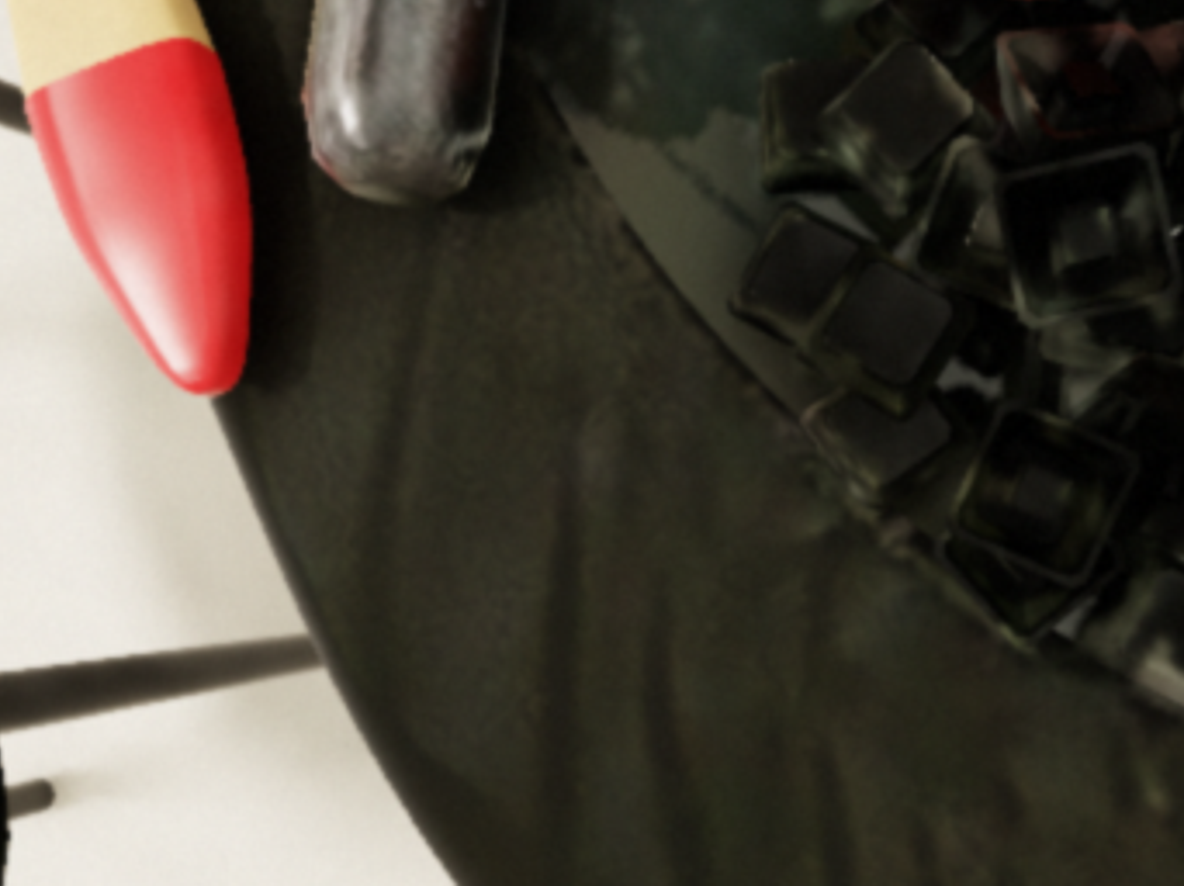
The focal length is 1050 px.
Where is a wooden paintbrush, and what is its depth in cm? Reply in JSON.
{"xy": [147, 202], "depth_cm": 14.7}
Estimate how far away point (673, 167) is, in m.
0.149
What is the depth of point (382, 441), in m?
0.155
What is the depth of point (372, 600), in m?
0.155
